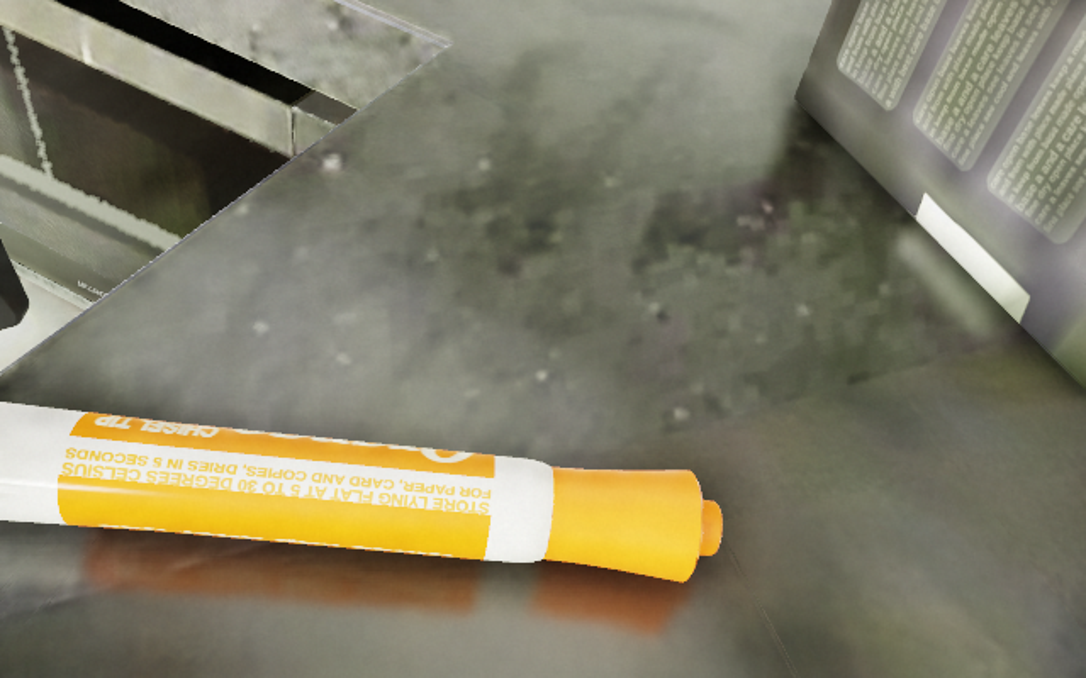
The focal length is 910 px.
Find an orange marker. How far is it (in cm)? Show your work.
Pixel: (100, 482)
Opposite edges: (268, 540), (278, 434)
Apparent span = √((278 − 268)² + (540 − 434)²) = 106 px
Real span ≈ 1.6 cm
Depth = focal length × real span / apparent span = 910 × 1.6 / 106 = 13.7 cm
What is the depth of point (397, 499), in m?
0.138
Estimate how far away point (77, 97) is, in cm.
61.9
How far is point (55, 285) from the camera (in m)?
0.800
